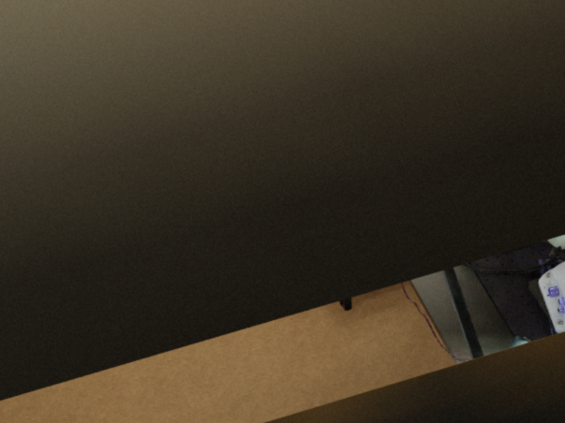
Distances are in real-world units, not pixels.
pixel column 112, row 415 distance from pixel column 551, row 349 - 2.77 m.
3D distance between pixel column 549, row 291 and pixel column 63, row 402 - 1.60 m.
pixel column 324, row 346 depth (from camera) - 4.95 m.
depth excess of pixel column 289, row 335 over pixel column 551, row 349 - 2.77 m.
